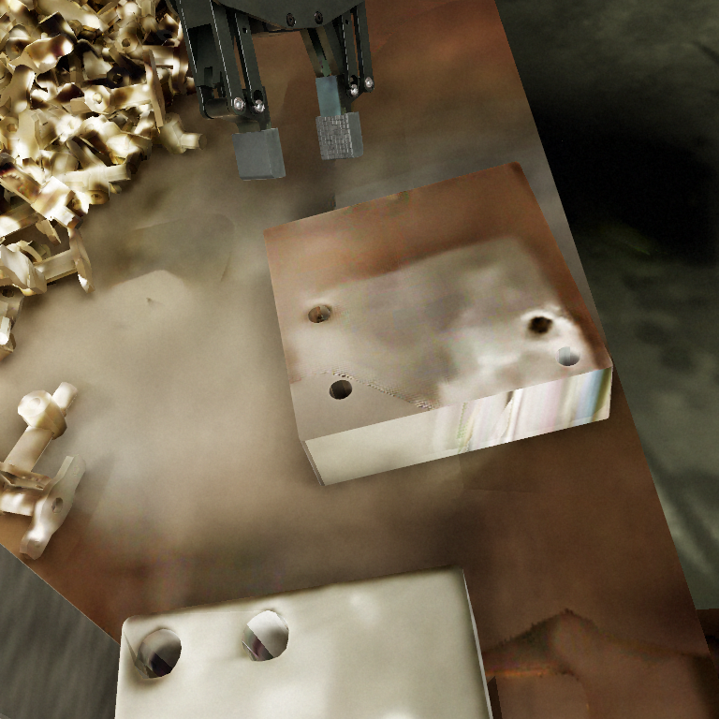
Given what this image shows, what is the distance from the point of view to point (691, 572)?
106.5 centimetres

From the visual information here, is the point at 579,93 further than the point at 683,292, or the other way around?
the point at 579,93

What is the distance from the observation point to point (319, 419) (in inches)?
11.80

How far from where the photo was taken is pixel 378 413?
297 millimetres

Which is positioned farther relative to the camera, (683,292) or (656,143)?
(656,143)

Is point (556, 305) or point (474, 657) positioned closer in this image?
point (474, 657)

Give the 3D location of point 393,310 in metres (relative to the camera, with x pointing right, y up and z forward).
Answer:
(0.013, 0.019, 0.325)

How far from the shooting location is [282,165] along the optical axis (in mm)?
322

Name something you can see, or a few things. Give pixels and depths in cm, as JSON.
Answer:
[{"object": "metal plate", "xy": [463, 357], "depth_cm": 30.5}, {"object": "brass fitting", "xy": [46, 416], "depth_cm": 34.8}]

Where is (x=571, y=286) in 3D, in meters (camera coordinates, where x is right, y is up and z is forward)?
(0.079, 0.027, 0.315)

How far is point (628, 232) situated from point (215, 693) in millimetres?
1338

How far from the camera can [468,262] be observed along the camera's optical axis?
333mm

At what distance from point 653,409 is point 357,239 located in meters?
0.972

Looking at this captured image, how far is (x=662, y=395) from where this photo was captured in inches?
48.43

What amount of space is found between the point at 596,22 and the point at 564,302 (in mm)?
1738

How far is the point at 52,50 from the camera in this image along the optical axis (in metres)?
0.456

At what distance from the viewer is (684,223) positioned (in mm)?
1427

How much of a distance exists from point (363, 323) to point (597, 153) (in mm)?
1380
